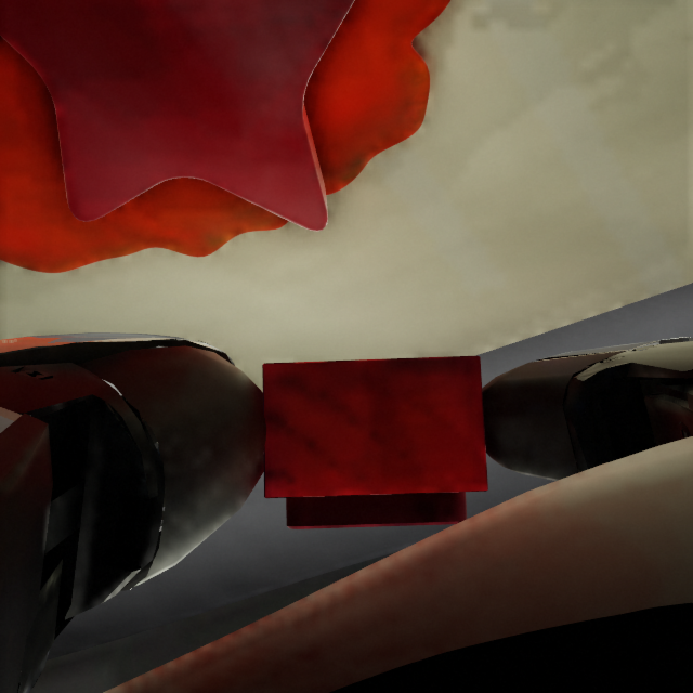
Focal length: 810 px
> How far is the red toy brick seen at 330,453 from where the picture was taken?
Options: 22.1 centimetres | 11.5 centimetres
11.5 centimetres
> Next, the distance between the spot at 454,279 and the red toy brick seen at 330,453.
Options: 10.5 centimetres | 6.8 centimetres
6.8 centimetres
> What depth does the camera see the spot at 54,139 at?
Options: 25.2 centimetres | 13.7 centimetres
13.7 centimetres
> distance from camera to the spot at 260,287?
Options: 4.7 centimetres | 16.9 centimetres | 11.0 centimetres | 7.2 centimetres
16.9 centimetres
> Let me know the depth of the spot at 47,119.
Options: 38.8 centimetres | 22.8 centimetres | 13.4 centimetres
13.4 centimetres
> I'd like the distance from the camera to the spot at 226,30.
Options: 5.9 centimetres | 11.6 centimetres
11.6 centimetres
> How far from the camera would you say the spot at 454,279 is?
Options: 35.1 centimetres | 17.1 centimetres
17.1 centimetres
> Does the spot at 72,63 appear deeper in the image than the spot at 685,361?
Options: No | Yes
Yes
